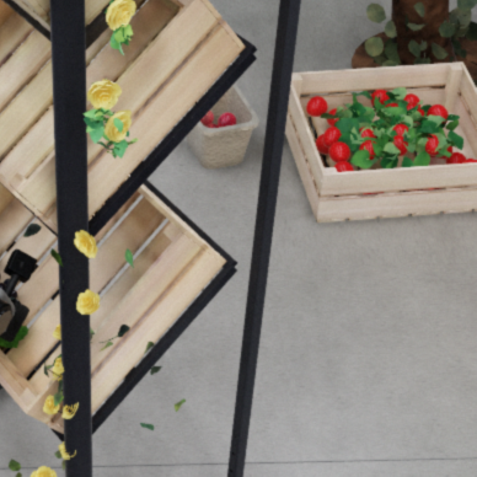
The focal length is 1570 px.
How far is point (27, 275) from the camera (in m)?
2.588
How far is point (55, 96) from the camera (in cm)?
208.1
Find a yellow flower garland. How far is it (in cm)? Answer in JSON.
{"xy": [53, 408], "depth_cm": 247.3}
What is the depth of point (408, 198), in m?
3.546
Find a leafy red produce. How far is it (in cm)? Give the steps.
Position in the image: (365, 135)
Edges: (324, 133), (458, 123)
Span in pixels = √((458 − 324)² + (133 − 123)²) = 134 px
Real span ≈ 32.6 cm
Depth = focal length × real span / span in pixels = 1570 × 32.6 / 134 = 382.0 cm
